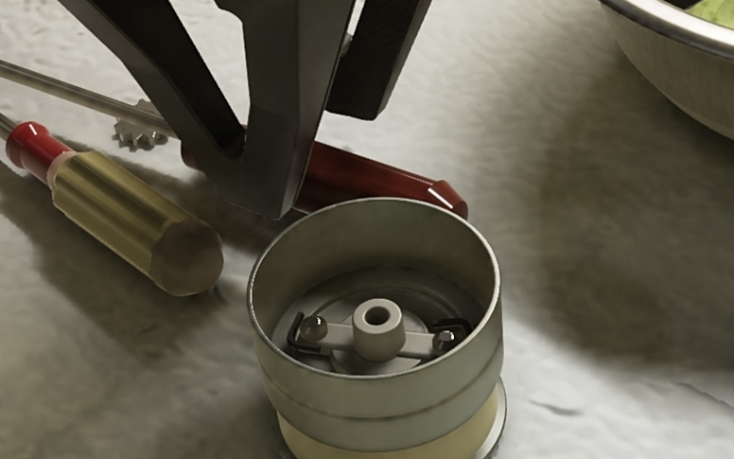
The yellow handled screwdriver located at [137, 216] sits 11.8 inches from the camera.
Looking through the camera, the reel spool located at [427, 350] is about 10.3 inches away.
The distance from the reel spool located at [427, 350] to the point at [535, 166] is 2.8 inches.
The range from the camera to the point at [282, 164] is 11.0 inches.
The point at [164, 121] has a depth from the camera of 12.8 inches.
